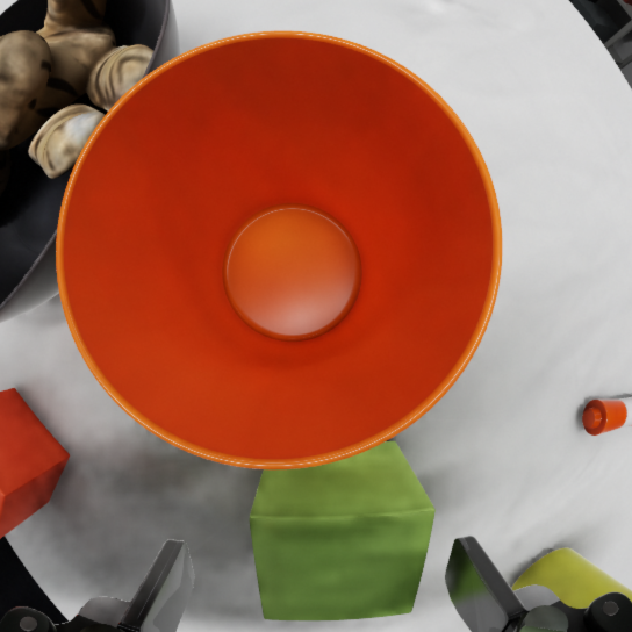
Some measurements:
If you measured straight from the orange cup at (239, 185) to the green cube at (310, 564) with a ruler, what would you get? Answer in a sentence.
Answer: My estimate is 0.122 metres.
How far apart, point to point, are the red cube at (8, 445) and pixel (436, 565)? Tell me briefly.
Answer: About 0.230 metres apart.
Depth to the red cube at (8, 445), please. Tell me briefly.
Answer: Approximately 0.099 metres.
